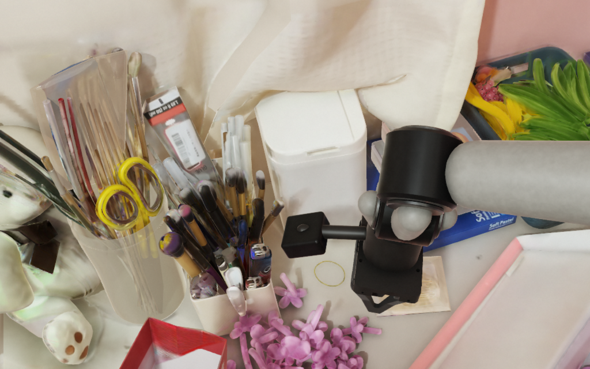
1. is the camera less than 35 cm away from the makeup brushes at [224, 221]
Return a boolean.
False
2. What's the z-distance of the yellow scissors at [128, 190] from the camera (cm)? Round it.
73
3. What's the distance from my viewpoint to the spot at [91, 46] (cm)? Round it.
72
4. Determine the distance from the yellow scissors at [128, 190] to the makeup brushes at [224, 221]. I need it in cm. Round it.
12
